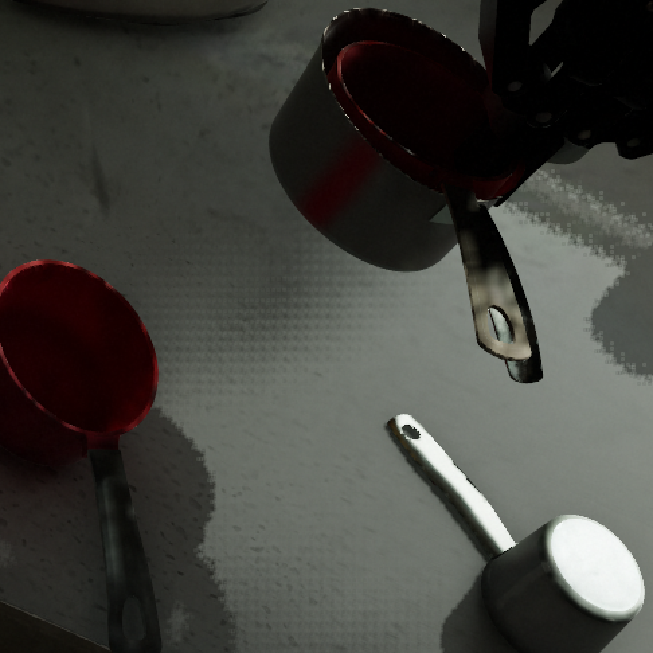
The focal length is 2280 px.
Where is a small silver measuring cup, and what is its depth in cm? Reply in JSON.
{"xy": [558, 594], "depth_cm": 82.7}
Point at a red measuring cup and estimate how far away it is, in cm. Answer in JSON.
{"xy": [54, 383], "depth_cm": 79.9}
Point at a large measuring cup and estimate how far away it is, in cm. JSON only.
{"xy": [355, 207], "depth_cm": 77.5}
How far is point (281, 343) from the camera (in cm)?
88.5
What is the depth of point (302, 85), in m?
0.785
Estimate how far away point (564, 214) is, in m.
1.037
